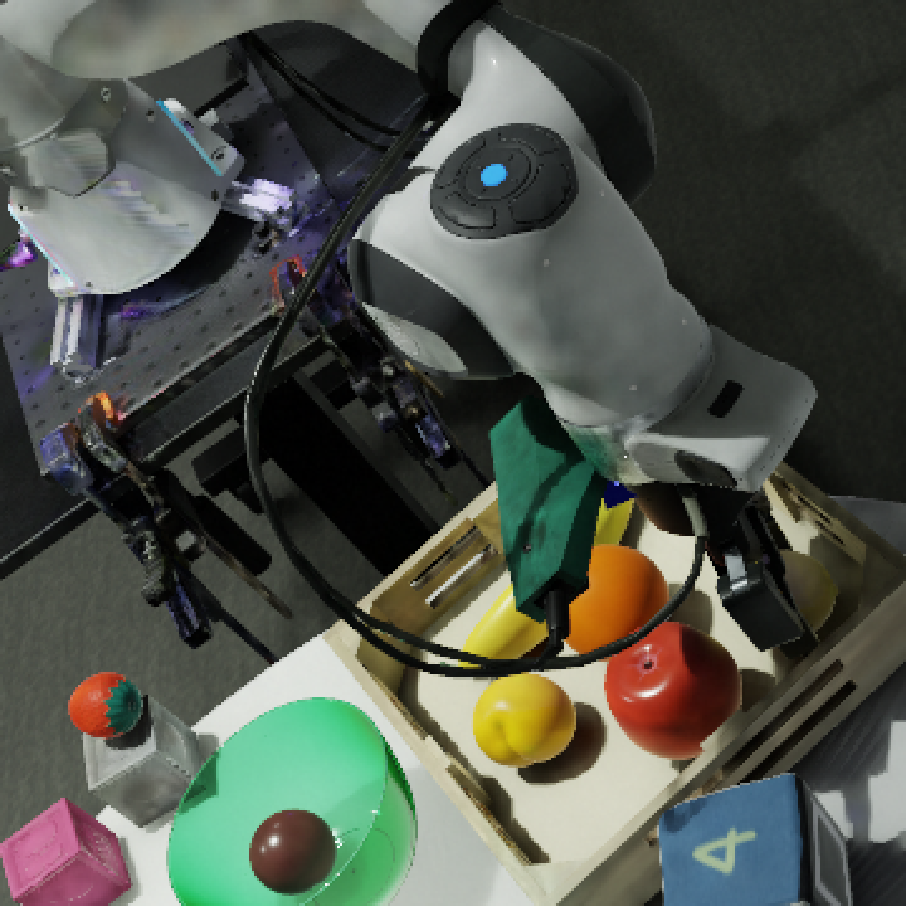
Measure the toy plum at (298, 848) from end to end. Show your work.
Real span ≈ 5.1 cm
Endpoints: (254, 871), (332, 832)
Span in pixels = √((332 − 254)² + (871 − 832)²) = 87 px
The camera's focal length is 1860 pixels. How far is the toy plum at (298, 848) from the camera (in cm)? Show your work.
Depth = focal length × real span / span in pixels = 1860 × 5.1 / 87 = 109.0 cm
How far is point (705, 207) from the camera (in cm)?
262.2
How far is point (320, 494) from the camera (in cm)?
159.9
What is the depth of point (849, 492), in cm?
218.9
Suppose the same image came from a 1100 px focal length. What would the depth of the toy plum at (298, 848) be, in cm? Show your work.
Depth = focal length × real span / span in pixels = 1100 × 5.1 / 87 = 64.5 cm
